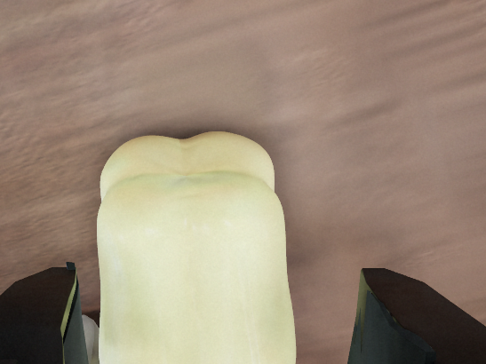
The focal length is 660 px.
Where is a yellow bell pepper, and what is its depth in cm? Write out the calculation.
Position in the image: (186, 209)
Edges: (100, 275), (286, 272)
Apparent size = sqrt((286 - 100)^2 + (275 - 272)^2) = 186 px
Actual size: about 3.7 cm
Depth = focal length * actual size / apparent size = 660 * 3.7 / 186 = 13.1 cm
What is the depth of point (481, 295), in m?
0.18
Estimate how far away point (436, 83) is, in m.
0.14
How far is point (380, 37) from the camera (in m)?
0.13
